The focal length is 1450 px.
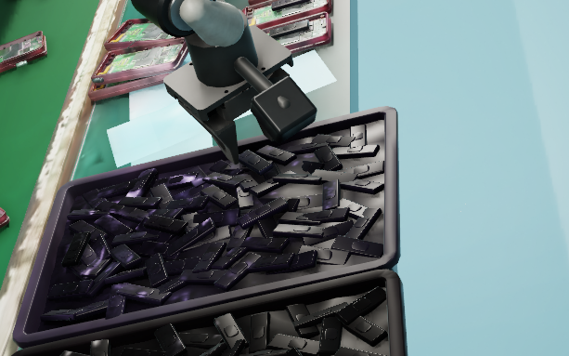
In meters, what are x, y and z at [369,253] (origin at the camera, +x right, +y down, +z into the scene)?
(0.070, 0.061, 1.184)

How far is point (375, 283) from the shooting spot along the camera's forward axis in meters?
1.142

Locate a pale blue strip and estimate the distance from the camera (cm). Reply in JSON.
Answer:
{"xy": [163, 127], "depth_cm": 154.5}

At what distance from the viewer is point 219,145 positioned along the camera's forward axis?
4.380 ft

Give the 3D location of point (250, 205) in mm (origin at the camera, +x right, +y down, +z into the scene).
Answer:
(-31, 25, 1296)

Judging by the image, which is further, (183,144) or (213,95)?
(183,144)

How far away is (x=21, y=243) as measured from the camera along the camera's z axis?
143.7cm

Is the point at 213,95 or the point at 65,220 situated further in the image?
the point at 65,220

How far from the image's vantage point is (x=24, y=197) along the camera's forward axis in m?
1.553

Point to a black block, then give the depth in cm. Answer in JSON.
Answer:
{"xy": [255, 160], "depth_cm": 134.3}

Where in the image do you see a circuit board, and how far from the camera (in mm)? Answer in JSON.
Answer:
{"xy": [9, 56], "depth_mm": 1856}

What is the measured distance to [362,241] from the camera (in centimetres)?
119.5

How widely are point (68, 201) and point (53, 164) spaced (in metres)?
0.151

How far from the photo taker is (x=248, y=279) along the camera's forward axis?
1.205 meters

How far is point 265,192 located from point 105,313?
0.185m

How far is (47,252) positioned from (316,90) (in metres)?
0.347

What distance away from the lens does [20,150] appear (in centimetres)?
165.1

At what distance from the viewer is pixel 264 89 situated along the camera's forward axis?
122.5 cm

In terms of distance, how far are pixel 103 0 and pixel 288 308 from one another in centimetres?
85.3
